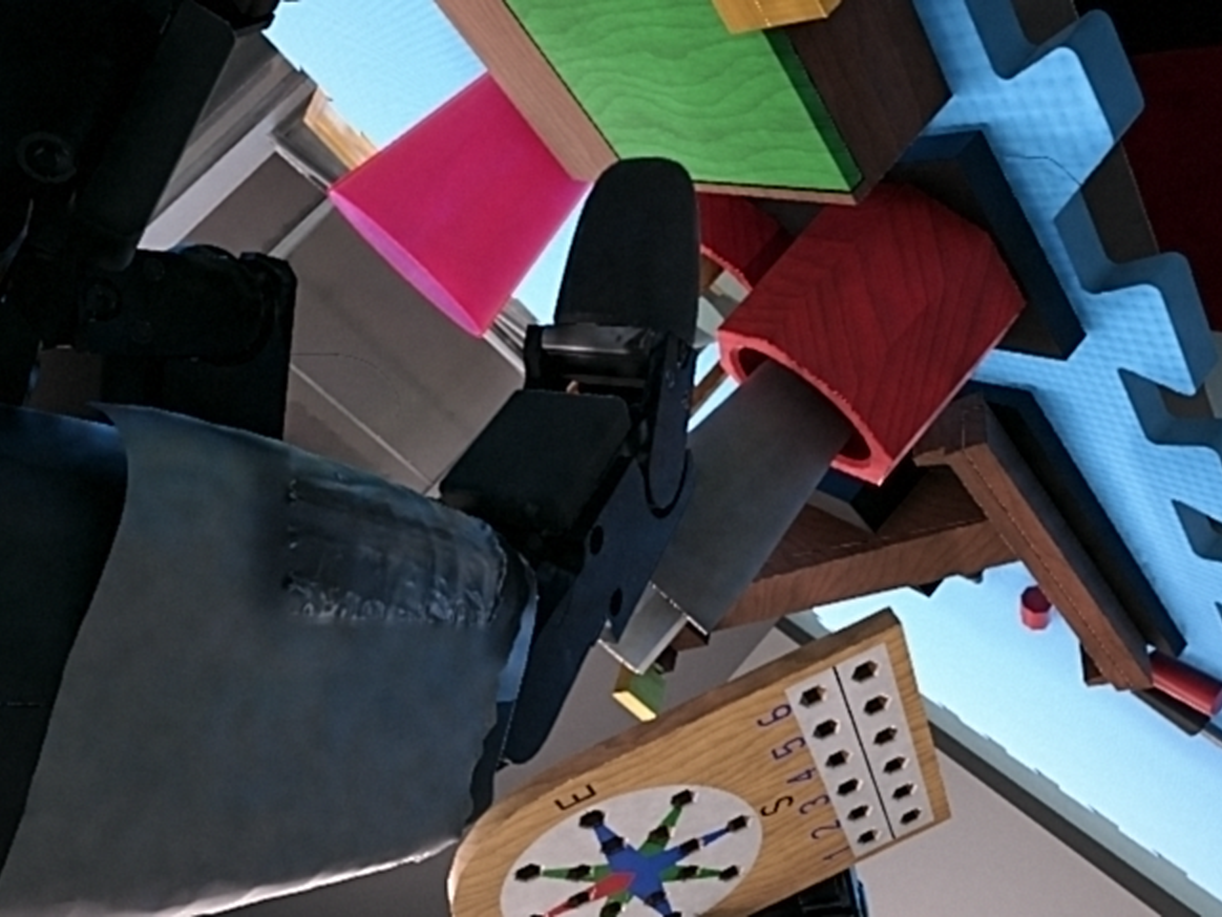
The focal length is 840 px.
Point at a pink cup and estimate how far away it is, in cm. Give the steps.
Location: (503, 199)
Edge pixels: (405, 132), (532, 265)
Size in the image = √((532 − 405)² + (265 − 132)²) = 184 px
Physical size ≈ 6.1 cm
Depth = focal length × physical size / size in the image = 840 × 6.1 / 184 = 27.8 cm
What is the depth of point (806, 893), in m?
0.343
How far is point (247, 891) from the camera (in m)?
0.066
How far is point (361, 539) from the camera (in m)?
0.072
